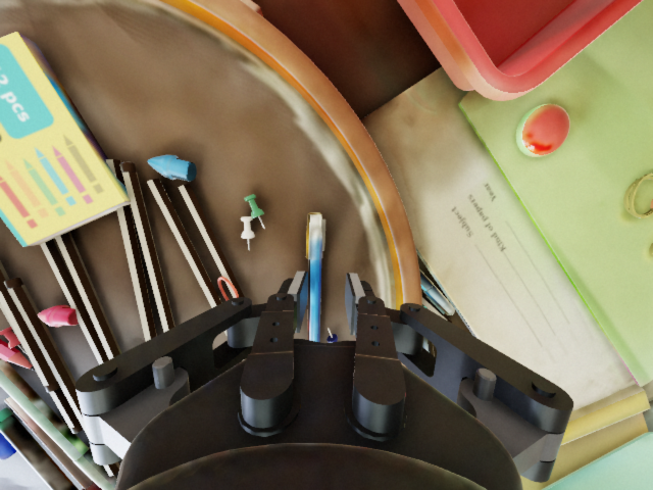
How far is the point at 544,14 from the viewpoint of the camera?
140 mm

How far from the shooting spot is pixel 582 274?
0.177 m

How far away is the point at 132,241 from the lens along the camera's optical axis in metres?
0.156

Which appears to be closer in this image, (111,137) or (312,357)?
(312,357)

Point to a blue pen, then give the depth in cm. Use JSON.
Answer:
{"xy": [312, 333], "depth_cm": 16.9}

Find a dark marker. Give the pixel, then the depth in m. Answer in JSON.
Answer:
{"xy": [39, 462], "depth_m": 0.189}

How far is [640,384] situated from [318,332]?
0.891 feet

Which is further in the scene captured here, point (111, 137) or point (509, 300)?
point (509, 300)

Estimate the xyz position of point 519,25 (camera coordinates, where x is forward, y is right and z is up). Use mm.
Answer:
(141, 114, 129)

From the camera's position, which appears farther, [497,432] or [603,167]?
[603,167]

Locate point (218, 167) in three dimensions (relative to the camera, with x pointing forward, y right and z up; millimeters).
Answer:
(154, -69, 49)

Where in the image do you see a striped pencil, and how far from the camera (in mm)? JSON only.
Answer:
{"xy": [19, 295], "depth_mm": 164}

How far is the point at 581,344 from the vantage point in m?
0.197

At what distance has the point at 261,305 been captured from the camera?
116 millimetres

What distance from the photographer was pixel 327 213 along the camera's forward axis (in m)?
0.161

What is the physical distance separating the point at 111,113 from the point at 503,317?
30.4 cm

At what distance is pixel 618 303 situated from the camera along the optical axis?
0.182 meters

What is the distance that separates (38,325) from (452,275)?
11.78 inches

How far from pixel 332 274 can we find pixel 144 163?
0.461ft

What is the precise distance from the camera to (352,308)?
0.400 ft

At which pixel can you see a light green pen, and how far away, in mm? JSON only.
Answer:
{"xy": [44, 418], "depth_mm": 183}
